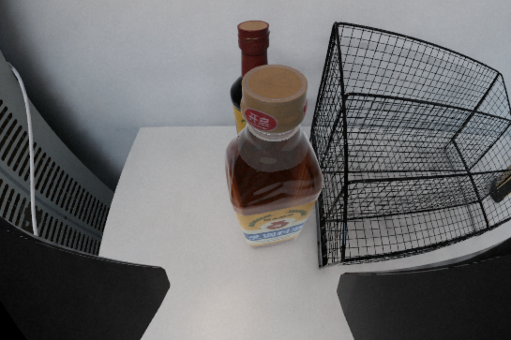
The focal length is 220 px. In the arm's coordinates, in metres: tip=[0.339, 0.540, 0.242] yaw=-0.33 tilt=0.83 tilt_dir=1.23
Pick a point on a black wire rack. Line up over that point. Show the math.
Black wire rack: at (319, 238)
Where the gripper would land: (262, 286)
Offset right in the picture ~ 0.084 m
Offset up in the picture ~ 0.071 m
Picture right, in the arm's axes = (cos(yaw), sin(yaw)) = (cos(-0.33), sin(-0.33)) = (0.946, -0.324)
Picture up, in the arm's axes = (-sin(yaw), cos(yaw)) = (0.324, 0.946)
Move = offset right * picture right + offset up * picture up = 0.084 * (0.946, -0.324) + 0.071 * (0.324, 0.946) = (0.102, 0.040) m
Target = tip + move = (0.339, 0.540) + (0.102, 0.040) = (0.441, 0.580) m
Distance to move = sqrt(0.102**2 + 0.040**2) = 0.110 m
Lined up to begin with (within 0.02 m)? 0.110 >= 0.02, so no
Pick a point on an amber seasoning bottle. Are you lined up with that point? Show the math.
Amber seasoning bottle: at (284, 167)
Where the gripper would land: (262, 286)
Offset right in the picture ~ 0.017 m
Offset up in the picture ~ 0.068 m
Picture right, in the arm's axes = (cos(yaw), sin(yaw)) = (cos(-0.33), sin(-0.33)) = (0.946, -0.324)
Picture up, in the arm's axes = (-sin(yaw), cos(yaw)) = (0.324, 0.946)
Move = offset right * picture right + offset up * picture up = 0.017 * (0.946, -0.324) + 0.068 * (0.324, 0.946) = (0.038, 0.059) m
Target = tip + move = (0.339, 0.540) + (0.038, 0.059) = (0.377, 0.599) m
Distance to move = sqrt(0.038**2 + 0.059**2) = 0.070 m
Lined up (within 0.02 m)? 0.070 >= 0.02, so no
